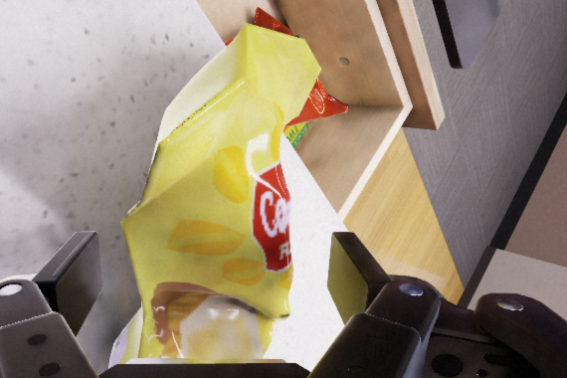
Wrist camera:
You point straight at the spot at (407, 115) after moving 18.4 cm right and 1.7 cm up.
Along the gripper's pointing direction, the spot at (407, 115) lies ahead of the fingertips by 28.7 cm.
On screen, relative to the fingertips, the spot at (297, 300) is lower.
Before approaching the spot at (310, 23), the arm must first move 8.3 cm right and 10.0 cm up.
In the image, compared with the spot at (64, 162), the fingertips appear lower.
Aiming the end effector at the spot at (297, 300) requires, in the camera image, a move down.
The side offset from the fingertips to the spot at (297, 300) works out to 4.8 cm right.
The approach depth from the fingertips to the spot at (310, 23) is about 28.4 cm.
